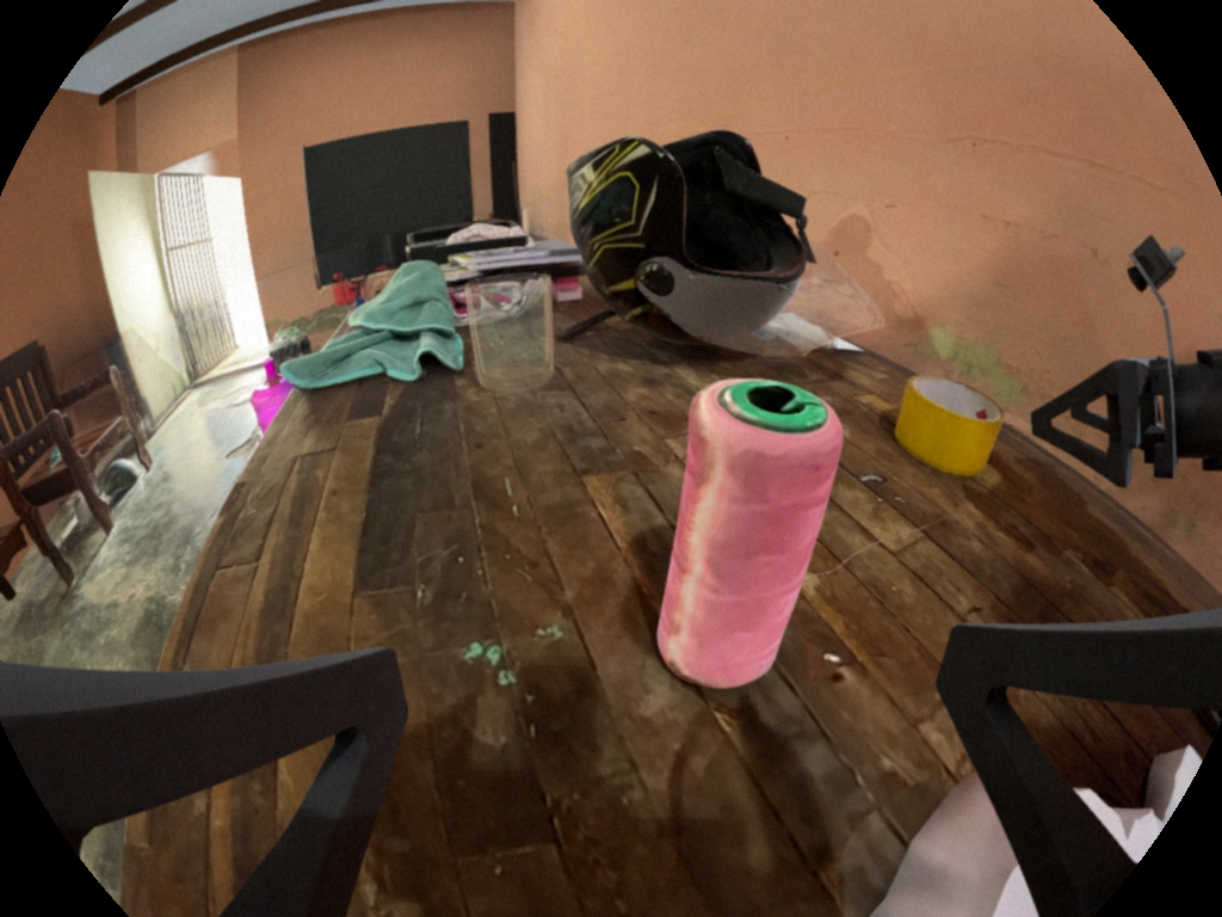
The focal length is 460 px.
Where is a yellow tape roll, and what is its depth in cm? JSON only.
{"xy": [964, 425], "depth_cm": 26.6}
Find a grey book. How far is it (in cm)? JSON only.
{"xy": [565, 248], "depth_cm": 64.9}
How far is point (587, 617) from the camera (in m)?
0.199
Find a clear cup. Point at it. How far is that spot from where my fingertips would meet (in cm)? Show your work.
Where the fingertips would meet: pixel (699, 694), depth ≈ 6.6 cm
Clear cup: pixel (505, 307), depth ≈ 36.3 cm
Forward = object depth - fingertip depth = 36.3 - 6.6 = 29.7 cm
Right of the fingertips ≈ -10.3 cm
Down from the fingertips ≈ -16.4 cm
Distance = √(forward² + right² + down²) = √(29.7² + (-10.3)² + (-16.4)²) = 35.5 cm
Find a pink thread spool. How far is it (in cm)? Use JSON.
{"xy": [735, 504], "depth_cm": 11.8}
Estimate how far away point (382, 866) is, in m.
0.097
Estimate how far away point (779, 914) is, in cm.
8.5
